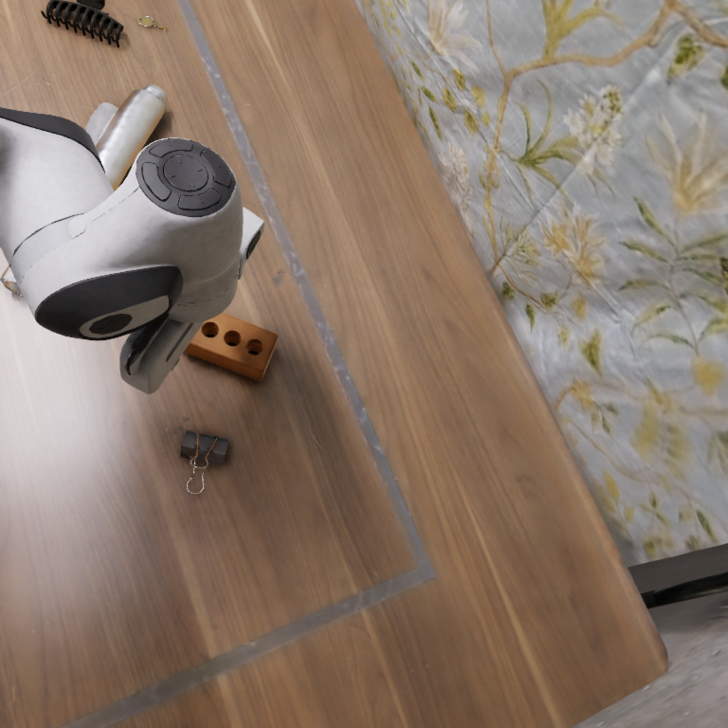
**Question:** Could you work out the distance between the binder clip at (196,448) and the brown block at (256,367)?
Options: 8 cm | 5 cm | 18 cm | 12 cm
**Answer:** 12 cm

**Question:** What distance separates point (488,239) from the camera?
Options: 98 cm | 46 cm | 22 cm | 10 cm
**Answer:** 98 cm

**Question:** Point (169,234) and the binder clip at (196,448): which of them is farther from the lens?
Options: the binder clip at (196,448) | point (169,234)
**Answer:** the binder clip at (196,448)

